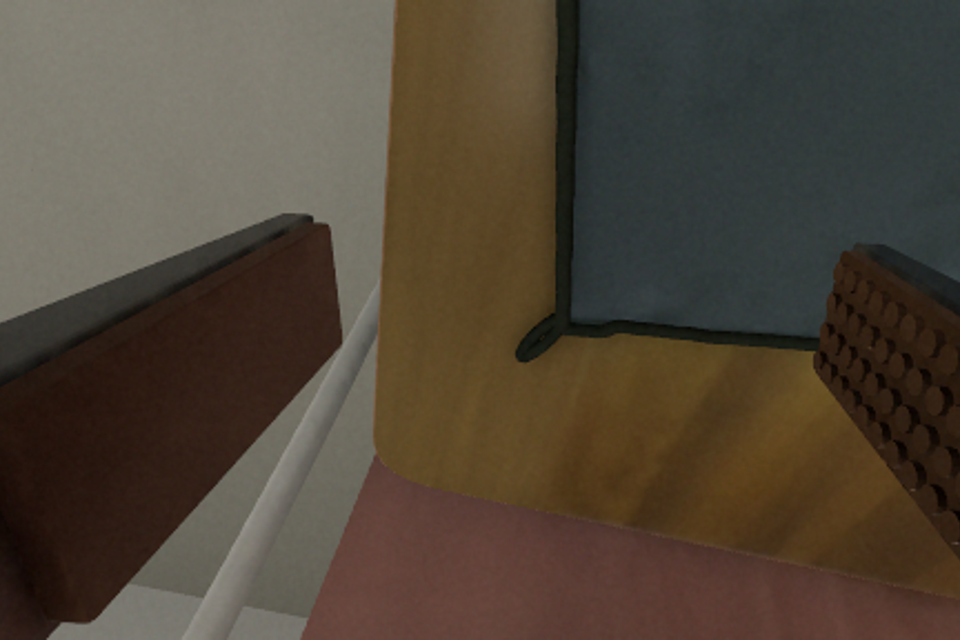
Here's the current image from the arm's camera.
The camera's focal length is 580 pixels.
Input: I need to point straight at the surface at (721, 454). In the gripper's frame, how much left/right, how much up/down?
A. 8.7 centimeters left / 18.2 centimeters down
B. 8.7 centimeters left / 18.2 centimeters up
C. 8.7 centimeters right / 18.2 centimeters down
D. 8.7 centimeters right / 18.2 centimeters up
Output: C
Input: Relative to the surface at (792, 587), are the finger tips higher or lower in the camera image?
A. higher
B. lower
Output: A
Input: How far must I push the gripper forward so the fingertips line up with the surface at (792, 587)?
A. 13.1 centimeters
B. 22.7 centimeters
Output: B
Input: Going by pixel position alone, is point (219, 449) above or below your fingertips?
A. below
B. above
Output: A
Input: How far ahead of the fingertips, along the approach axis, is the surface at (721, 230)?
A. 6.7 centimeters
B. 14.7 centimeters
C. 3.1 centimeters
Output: B
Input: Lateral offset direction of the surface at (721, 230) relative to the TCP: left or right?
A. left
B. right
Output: B
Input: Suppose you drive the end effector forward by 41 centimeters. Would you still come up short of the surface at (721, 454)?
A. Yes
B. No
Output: B
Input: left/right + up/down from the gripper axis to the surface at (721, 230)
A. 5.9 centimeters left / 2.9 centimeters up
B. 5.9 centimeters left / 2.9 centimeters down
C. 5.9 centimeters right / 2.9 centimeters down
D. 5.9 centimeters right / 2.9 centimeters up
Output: C
